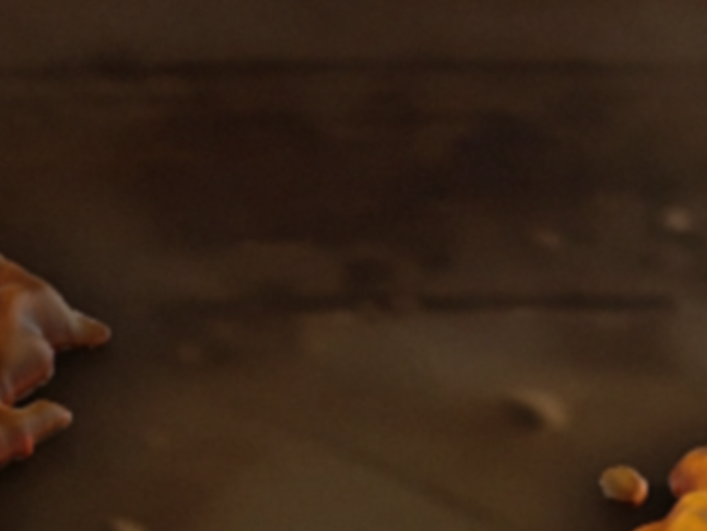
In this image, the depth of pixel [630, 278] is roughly 997 mm.
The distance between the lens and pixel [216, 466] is 966 mm.
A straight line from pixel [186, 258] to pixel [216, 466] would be 37 mm long.
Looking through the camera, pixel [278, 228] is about 1001 mm away.
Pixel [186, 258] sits 995 mm from the camera.
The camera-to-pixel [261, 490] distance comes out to 963 mm.
